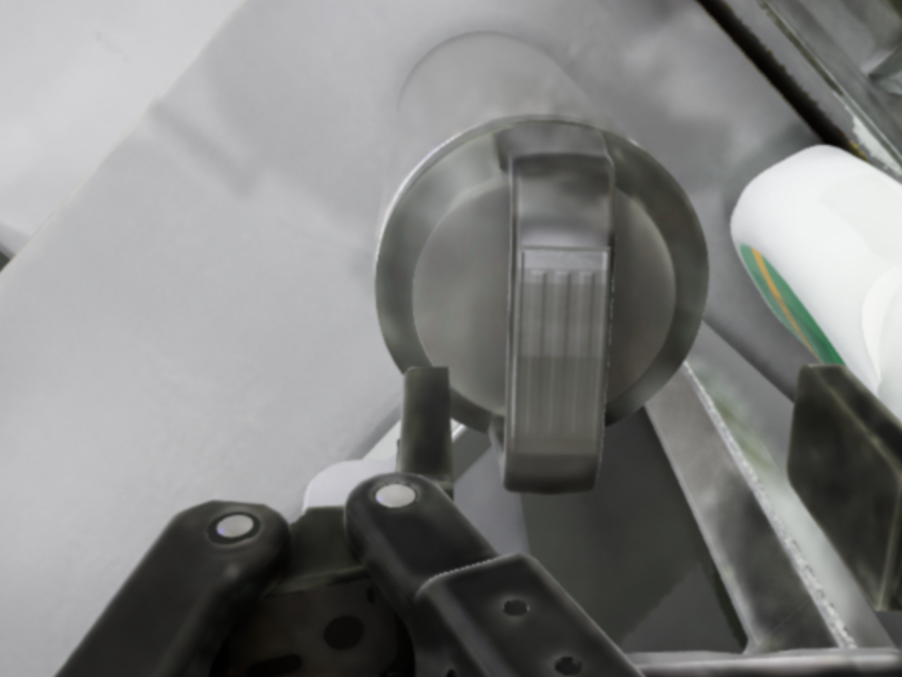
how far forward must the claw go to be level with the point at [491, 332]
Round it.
5 centimeters
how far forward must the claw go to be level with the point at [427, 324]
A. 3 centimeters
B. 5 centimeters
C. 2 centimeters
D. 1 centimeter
B. 5 centimeters
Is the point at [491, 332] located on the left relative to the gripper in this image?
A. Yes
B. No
A. Yes
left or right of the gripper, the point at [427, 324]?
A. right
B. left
B. left
